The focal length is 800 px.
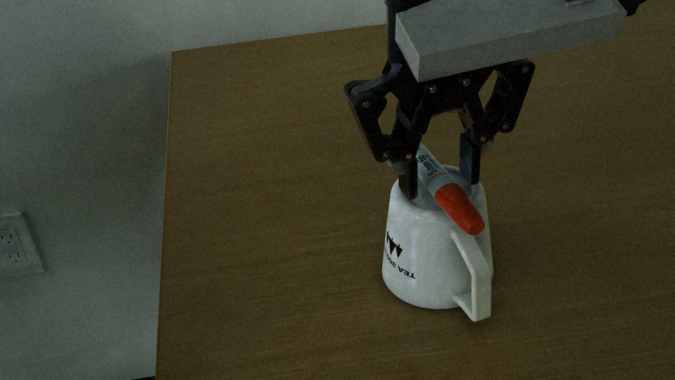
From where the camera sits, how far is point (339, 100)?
37.08 inches

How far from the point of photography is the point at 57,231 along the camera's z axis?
4.056 ft

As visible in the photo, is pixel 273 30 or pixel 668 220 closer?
pixel 668 220

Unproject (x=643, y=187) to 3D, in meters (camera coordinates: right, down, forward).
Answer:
(0.294, -0.003, 0.767)

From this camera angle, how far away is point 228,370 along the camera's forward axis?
61.9 centimetres

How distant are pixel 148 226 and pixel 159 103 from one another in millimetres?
221

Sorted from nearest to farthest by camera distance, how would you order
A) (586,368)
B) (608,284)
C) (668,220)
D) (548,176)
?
1. (586,368)
2. (608,284)
3. (668,220)
4. (548,176)

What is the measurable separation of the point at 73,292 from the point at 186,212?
61.6cm

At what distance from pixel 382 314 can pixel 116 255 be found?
738mm

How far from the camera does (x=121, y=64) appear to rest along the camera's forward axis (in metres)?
1.091

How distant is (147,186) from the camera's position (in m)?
1.213

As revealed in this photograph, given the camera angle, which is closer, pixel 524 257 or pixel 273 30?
pixel 524 257

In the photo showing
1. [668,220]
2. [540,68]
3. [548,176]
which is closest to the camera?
[668,220]

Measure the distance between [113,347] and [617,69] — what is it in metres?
0.948

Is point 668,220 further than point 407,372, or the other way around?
point 668,220

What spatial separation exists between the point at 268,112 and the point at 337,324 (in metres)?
0.353

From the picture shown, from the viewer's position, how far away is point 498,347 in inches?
24.36

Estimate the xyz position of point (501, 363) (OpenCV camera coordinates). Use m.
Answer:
(0.124, 0.132, 0.605)

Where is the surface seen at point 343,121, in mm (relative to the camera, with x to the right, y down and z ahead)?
(6, -77, 902)

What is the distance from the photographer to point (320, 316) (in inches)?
25.92

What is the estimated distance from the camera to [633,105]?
887 mm

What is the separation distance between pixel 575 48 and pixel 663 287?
0.433 metres

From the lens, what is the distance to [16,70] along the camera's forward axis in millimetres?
1073
